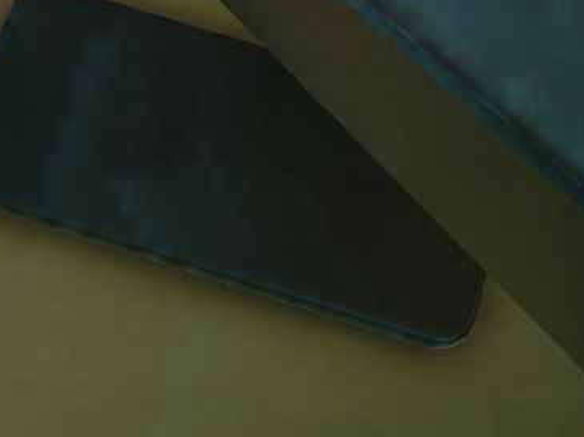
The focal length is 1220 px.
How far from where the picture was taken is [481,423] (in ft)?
1.112

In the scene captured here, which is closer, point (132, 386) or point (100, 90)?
point (132, 386)

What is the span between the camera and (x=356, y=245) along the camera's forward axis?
13.61 inches

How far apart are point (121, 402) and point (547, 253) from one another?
8.17 inches

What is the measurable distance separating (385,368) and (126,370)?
72mm

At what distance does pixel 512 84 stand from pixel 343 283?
21.6cm

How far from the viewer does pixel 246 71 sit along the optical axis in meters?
0.362

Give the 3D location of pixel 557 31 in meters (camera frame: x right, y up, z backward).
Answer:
(0.028, 0.020, -0.129)

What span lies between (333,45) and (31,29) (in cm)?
20.7

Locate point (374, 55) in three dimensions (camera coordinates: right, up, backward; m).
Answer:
(0.010, 0.021, -0.156)

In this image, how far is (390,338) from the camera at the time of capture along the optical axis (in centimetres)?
34.5

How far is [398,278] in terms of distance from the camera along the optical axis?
34.3 cm

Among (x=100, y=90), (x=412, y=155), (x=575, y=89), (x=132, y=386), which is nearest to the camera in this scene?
(x=575, y=89)

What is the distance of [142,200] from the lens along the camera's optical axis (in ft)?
1.133

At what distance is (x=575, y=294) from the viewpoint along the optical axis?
0.486 ft

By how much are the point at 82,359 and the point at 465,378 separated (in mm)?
106

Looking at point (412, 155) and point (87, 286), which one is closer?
point (412, 155)

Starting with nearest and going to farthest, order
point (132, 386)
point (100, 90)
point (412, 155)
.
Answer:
point (412, 155) < point (132, 386) < point (100, 90)

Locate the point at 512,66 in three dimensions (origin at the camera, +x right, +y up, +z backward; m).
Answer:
(0.023, 0.016, -0.129)

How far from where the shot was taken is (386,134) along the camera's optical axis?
18.6cm

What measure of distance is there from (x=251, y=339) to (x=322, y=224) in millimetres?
38

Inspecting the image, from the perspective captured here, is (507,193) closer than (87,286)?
Yes

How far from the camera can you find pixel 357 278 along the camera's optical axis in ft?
1.122
